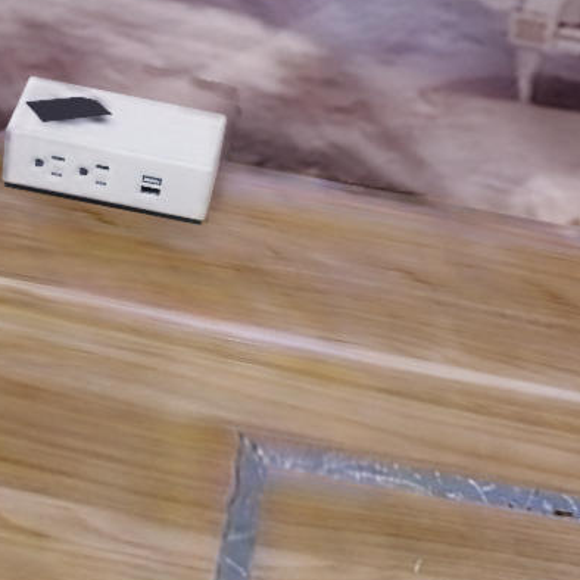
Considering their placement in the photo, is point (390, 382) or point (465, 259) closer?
point (390, 382)

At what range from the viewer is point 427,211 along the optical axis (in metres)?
1.16

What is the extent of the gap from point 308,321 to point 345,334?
0.03m

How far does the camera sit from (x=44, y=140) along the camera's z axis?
107.6 centimetres

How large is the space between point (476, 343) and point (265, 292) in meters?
0.14

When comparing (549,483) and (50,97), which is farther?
(50,97)

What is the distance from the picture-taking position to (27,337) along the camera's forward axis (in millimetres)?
996

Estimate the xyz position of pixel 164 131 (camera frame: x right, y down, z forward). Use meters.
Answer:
(-0.085, -0.107, 1.102)

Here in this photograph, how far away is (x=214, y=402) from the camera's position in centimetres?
98.0

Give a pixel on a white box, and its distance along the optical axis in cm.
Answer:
[56,128], 108.3 cm

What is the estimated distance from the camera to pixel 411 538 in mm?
924

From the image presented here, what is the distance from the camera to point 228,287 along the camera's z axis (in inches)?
41.87

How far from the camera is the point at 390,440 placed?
3.218 feet

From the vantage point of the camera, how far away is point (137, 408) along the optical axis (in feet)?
3.17

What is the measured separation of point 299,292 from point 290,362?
0.07m

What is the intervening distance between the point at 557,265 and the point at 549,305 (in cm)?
4.6

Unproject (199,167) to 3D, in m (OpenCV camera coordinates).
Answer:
(-0.060, -0.081, 1.078)

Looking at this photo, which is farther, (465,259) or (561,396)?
(465,259)
